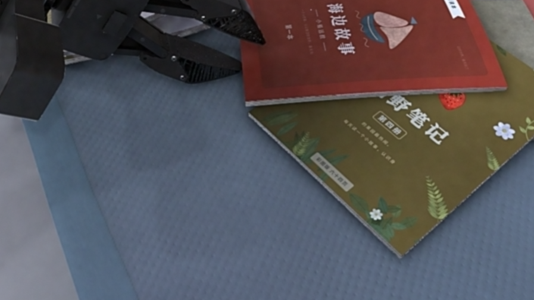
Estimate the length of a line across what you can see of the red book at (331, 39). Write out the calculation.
Actual size: about 22.0 cm
Edges: (240, 45), (484, 30)
Apparent size = sqrt((484 - 240)^2 + (45 - 30)^2) = 244 px
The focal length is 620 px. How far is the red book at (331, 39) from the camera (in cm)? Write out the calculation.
Distance from the camera = focal length * actual size / apparent size = 620 * 22.0 / 244 = 55.9 cm
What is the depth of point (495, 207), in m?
0.465
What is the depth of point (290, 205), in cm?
46.2
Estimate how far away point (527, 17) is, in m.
0.591
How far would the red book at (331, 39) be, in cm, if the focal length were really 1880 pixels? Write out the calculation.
Distance from the camera = focal length * actual size / apparent size = 1880 * 22.0 / 244 = 169.5 cm
